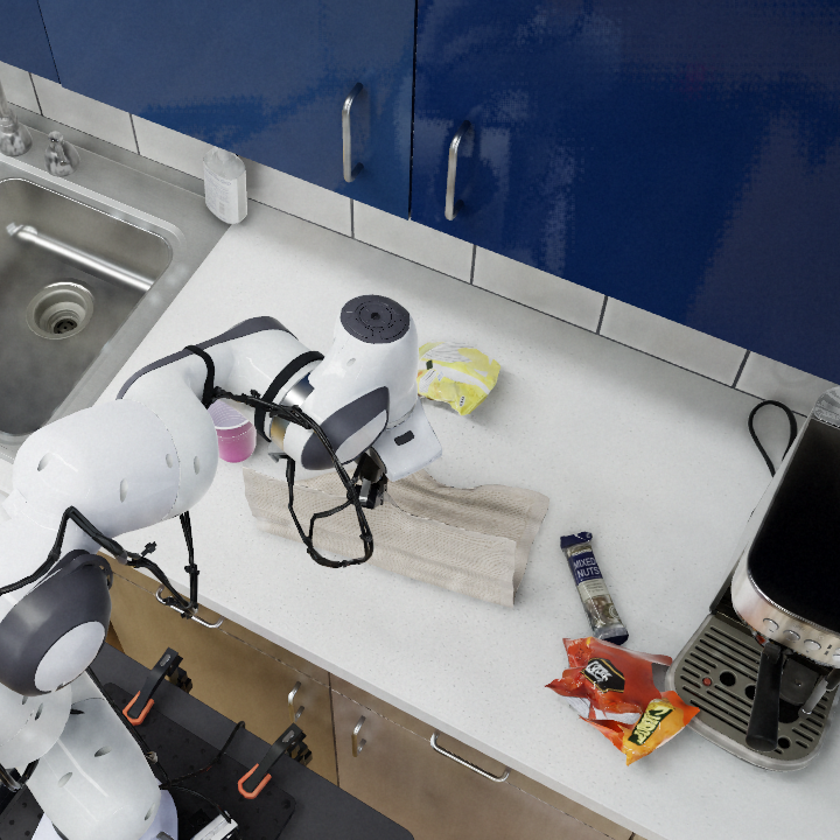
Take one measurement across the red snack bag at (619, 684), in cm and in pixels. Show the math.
True span ≈ 11.4 cm
Edges: (563, 670), (661, 695)
Span in the image = √((661 − 563)² + (695 − 670)²) = 101 px
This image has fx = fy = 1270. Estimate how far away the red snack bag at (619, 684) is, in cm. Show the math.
Distance from the camera = focal length × true span / span in the image = 1270 × 11.4 / 101 = 143.3 cm
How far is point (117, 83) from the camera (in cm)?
133.8
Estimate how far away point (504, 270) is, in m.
1.847
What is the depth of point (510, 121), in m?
1.081
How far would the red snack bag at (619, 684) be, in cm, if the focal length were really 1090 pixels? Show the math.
Distance from the camera = focal length × true span / span in the image = 1090 × 11.4 / 101 = 123.0 cm
